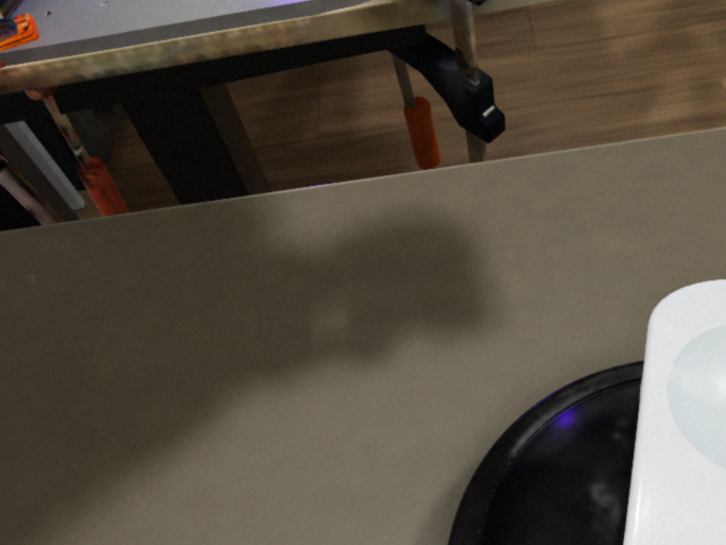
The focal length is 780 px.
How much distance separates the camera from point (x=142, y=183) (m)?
approx. 1.60 meters
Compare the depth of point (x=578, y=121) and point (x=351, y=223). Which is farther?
point (x=578, y=121)
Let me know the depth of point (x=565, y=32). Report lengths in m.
approx. 1.61 meters
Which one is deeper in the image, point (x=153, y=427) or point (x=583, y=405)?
point (x=153, y=427)
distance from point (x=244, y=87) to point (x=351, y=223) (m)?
approx. 1.56 meters
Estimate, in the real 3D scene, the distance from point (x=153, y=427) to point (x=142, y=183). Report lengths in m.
approx. 1.48 meters
